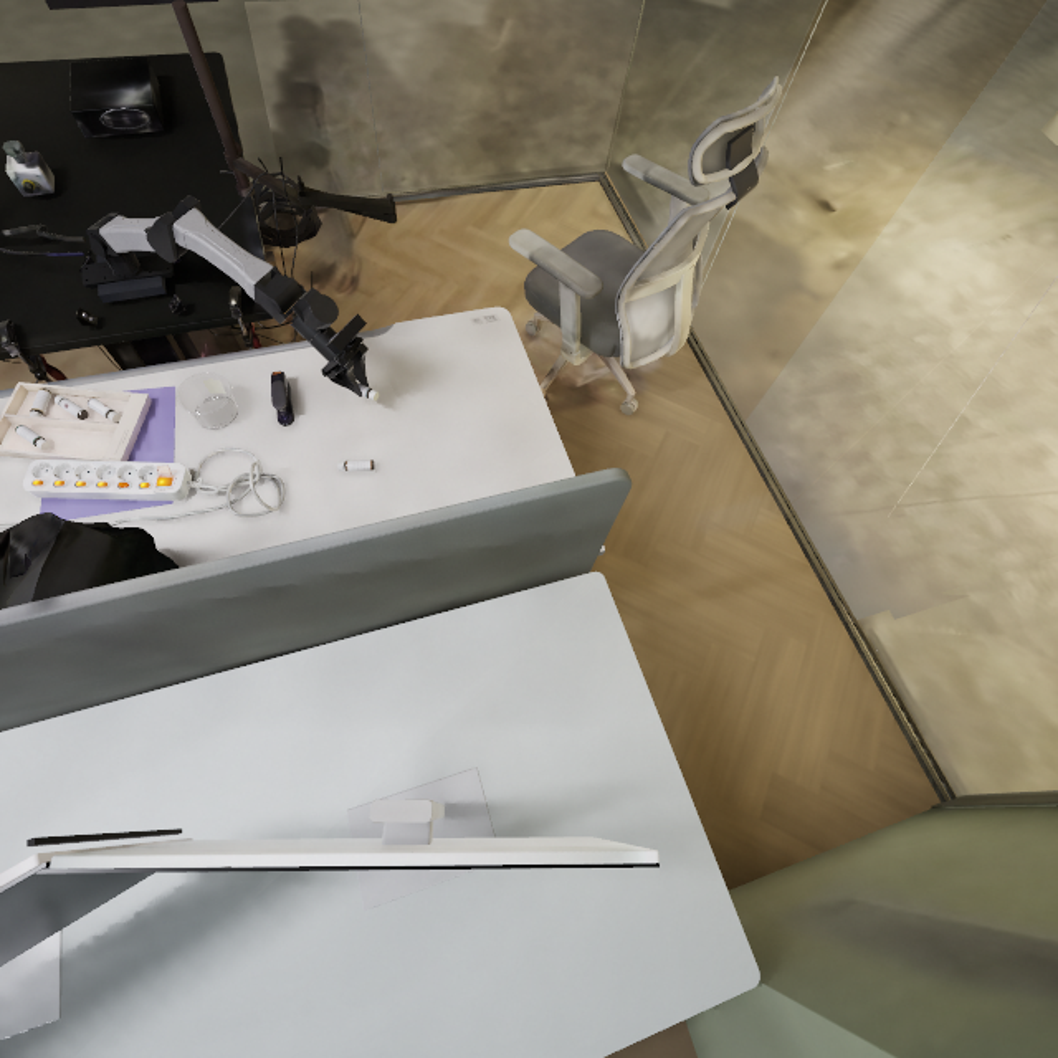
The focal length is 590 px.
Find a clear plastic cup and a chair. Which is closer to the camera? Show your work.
Clear plastic cup: at (205, 392), depth ≈ 137.5 cm
Chair: at (657, 293), depth ≈ 191.1 cm
Compare the depths: 137.5 < 191.1
Closer to the camera: clear plastic cup
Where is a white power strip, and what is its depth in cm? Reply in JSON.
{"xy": [60, 473], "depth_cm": 125.0}
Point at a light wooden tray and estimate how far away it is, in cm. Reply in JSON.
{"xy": [60, 427], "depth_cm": 131.9}
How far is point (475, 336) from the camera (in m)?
1.556
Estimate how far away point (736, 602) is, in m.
2.073
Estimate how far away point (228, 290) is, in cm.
149.5
